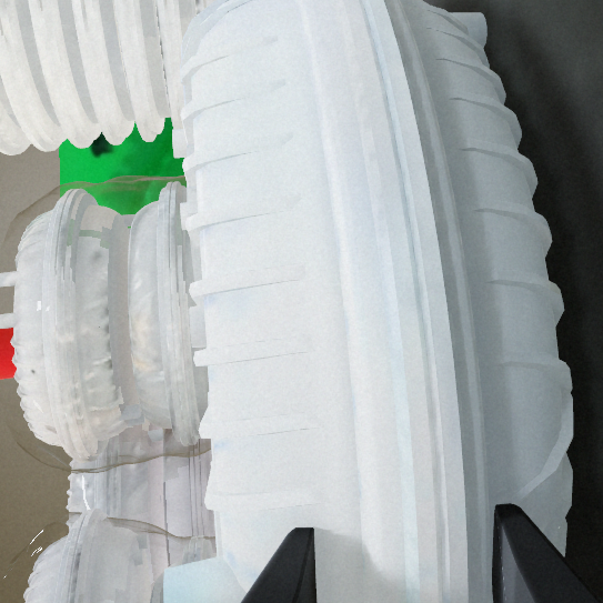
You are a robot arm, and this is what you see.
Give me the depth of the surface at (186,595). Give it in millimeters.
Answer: That's 120 mm.
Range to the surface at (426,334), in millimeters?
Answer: The depth is 96 mm.
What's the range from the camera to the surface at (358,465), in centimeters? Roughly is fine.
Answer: 11 cm, roughly.
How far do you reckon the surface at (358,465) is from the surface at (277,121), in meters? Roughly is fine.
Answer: My estimate is 0.05 m.
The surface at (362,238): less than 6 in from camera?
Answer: yes
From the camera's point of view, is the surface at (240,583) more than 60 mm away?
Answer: yes
